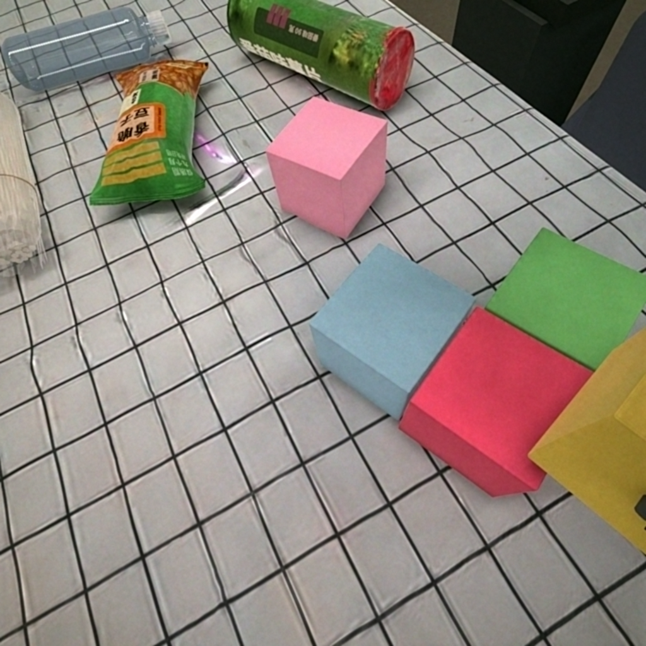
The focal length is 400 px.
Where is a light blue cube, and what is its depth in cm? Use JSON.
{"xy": [364, 342], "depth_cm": 22.7}
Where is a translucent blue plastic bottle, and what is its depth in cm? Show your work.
Pixel: (99, 53)
Edge pixels: (8, 68), (151, 29)
Span in pixels = √((151 - 8)² + (68 - 29)²) = 148 px
Real span ≈ 16.1 cm
Depth = focal length × real span / span in pixels = 400 × 16.1 / 148 = 43.5 cm
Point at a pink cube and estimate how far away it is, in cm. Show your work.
Pixel: (313, 185)
Edge pixels: (300, 217), (353, 109)
Span in pixels = √((353 - 300)² + (217 - 109)²) = 120 px
Real span ≈ 9.4 cm
Depth = focal length × real span / span in pixels = 400 × 9.4 / 120 = 31.3 cm
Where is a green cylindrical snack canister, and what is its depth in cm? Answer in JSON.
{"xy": [294, 33], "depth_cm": 39.8}
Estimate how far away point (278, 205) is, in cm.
36.9
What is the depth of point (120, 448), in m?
0.283
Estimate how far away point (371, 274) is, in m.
0.247
